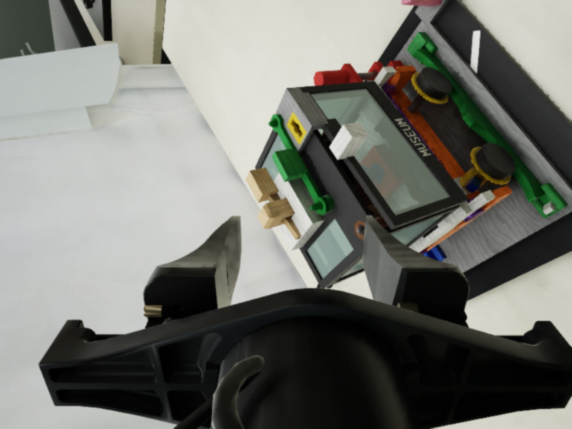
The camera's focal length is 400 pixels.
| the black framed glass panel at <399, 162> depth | 34.0 centimetres |
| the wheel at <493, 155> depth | 36.7 centimetres |
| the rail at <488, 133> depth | 38.8 centimetres |
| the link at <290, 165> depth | 33.7 centimetres |
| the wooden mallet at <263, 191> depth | 36.7 centimetres |
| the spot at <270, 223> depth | 35.8 centimetres |
